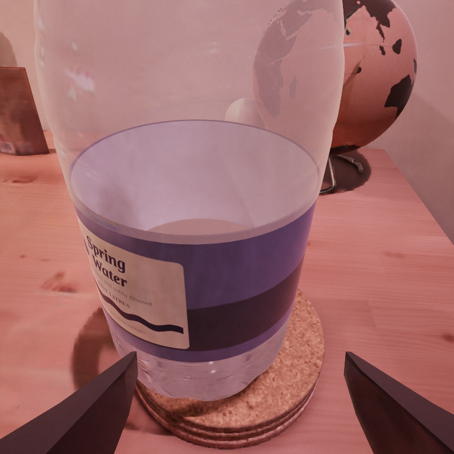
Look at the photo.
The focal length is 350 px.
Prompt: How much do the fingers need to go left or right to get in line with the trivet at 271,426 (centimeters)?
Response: 2.9 cm right

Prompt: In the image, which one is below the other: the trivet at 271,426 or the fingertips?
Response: the trivet at 271,426

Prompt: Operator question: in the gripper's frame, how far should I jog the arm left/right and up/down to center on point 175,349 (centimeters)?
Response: 3.6 cm left / 3.3 cm down

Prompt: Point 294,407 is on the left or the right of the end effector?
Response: right

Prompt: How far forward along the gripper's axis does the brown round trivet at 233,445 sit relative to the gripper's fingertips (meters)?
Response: 0.099 m

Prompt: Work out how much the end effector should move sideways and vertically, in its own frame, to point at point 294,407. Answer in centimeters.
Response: 4.6 cm right / 11.3 cm down

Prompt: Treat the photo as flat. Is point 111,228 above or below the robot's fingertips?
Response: above

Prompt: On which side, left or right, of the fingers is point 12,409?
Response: left

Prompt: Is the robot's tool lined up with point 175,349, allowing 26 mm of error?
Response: no

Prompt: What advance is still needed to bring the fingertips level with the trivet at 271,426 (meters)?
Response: 0.102 m

